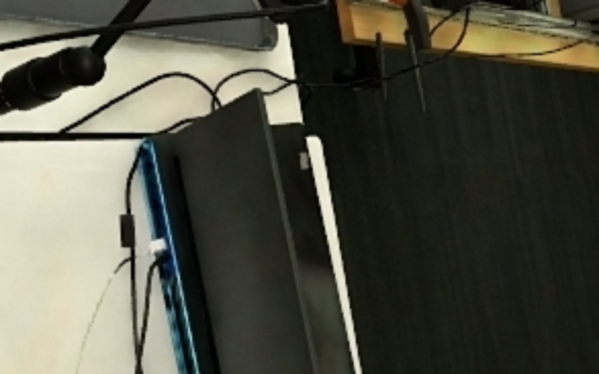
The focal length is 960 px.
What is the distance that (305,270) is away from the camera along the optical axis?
1.293 meters

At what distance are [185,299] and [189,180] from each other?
0.138 m

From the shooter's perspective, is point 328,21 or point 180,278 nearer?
point 180,278

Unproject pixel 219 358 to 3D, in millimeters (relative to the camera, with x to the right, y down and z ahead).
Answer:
(-92, 199, 1113)

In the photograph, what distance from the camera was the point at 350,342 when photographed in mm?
1365

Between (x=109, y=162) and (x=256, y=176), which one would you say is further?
(x=109, y=162)

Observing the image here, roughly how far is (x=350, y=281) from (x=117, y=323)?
148.9 cm

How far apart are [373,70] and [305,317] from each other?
1.736 m

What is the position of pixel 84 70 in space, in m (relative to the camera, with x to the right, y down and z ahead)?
(-0.152, -0.082, 0.674)

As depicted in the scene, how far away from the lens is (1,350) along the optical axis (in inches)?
37.77

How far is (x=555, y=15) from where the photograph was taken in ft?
7.001

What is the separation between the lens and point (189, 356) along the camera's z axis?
112.1cm

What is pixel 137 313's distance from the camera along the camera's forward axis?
1094 millimetres

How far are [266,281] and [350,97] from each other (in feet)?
5.780

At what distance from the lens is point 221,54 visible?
130.2 centimetres

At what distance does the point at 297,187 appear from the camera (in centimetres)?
131.3
